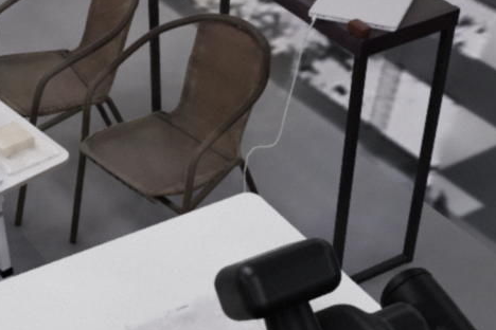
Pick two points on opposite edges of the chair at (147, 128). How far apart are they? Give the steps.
True size ≈ 52.3 cm
Edge pixels: (81, 122), (241, 138)
Apparent size = √((241 - 81)² + (138 - 122)²) = 161 px
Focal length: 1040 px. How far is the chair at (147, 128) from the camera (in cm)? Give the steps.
Distance = focal length × true size / apparent size = 1040 × 52.3 / 161 = 337.8 cm
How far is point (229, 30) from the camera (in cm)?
333.0
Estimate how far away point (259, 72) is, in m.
3.23
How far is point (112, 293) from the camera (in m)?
2.27
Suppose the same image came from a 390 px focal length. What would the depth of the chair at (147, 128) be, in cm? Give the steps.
Distance = focal length × true size / apparent size = 390 × 52.3 / 161 = 126.7 cm
